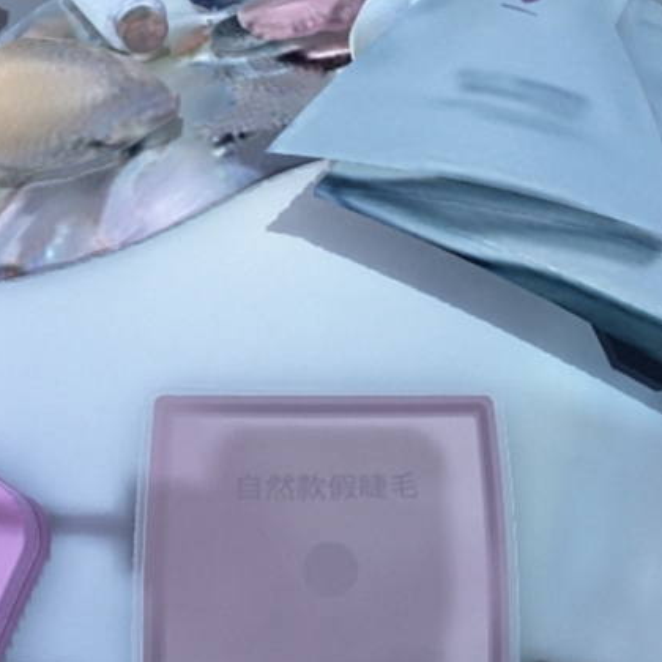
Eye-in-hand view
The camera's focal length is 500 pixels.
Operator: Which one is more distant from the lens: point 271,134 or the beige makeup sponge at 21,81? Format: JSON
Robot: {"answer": "point 271,134"}
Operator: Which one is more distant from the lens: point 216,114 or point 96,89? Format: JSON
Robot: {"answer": "point 216,114"}
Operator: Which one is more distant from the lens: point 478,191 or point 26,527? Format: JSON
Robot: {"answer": "point 478,191"}
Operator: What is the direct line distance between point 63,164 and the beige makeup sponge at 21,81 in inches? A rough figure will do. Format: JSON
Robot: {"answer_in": 1}
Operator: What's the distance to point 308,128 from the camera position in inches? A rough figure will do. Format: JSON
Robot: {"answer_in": 4}
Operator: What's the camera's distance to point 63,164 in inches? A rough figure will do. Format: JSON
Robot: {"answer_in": 5}
